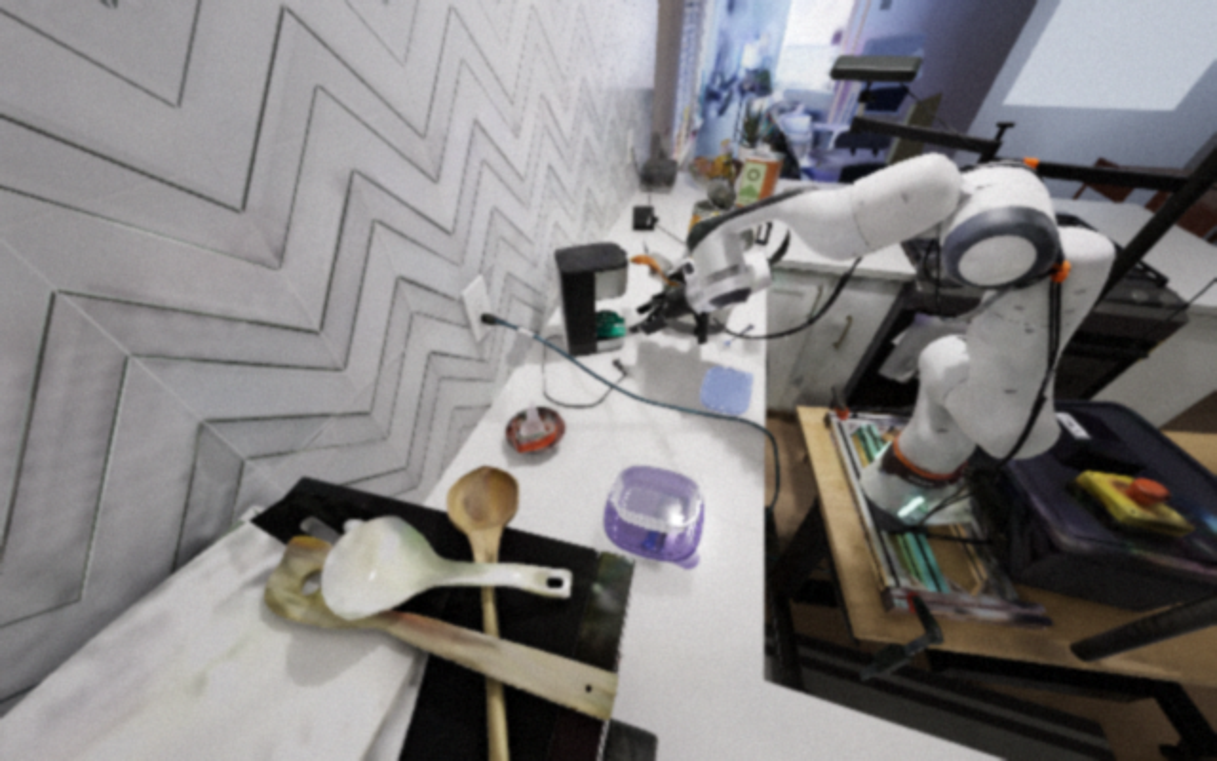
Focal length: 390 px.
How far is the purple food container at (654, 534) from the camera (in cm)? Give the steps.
True span ≈ 15.8 cm
Opposite edges: (607, 533), (701, 535)
Span in the image = √((701 − 607)² + (535 − 533)²) = 94 px
Depth = focal length × true span ÷ span in the image = 390 × 15.8 ÷ 94 = 65.6 cm
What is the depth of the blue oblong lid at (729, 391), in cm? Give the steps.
True span ≈ 11.9 cm
Opposite edges: (701, 384), (750, 397)
Span in the image = √((750 − 701)² + (397 − 384)²) = 51 px
Depth = focal length × true span ÷ span in the image = 390 × 11.9 ÷ 51 = 91.0 cm
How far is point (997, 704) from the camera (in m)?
1.24
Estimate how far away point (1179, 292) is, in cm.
128.0
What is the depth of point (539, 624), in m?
0.32
